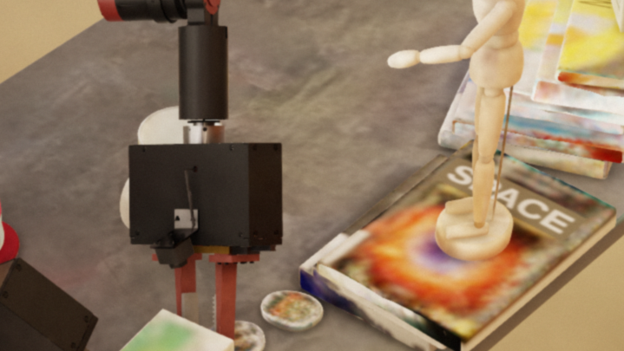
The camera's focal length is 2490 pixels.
### In this picture, how far from the camera is the yellow book at (x=594, y=32)? Roughly is fine. Answer in a sentence.
The distance from the camera to the yellow book at (x=594, y=32) is 2.4 metres.

### Depth to the dark space book at (x=560, y=221), please. Roughly is fine. Answer in a sentence.
In this image, the depth of the dark space book at (x=560, y=221) is roughly 2.3 metres.

### Would you say the multicolored book at (x=521, y=131) sits under 5 metres away from the camera? Reply YES or NO.
YES

### Less than 1 metre from the camera: is that where the wooden figure mannequin at (x=457, y=226) is? Reply YES or NO.
NO

### How far is the whitish book at (x=580, y=98) from where the picture was taken? Roughly is fine. Answer in a sentence.
The camera sees the whitish book at (x=580, y=98) at a depth of 2.3 metres.

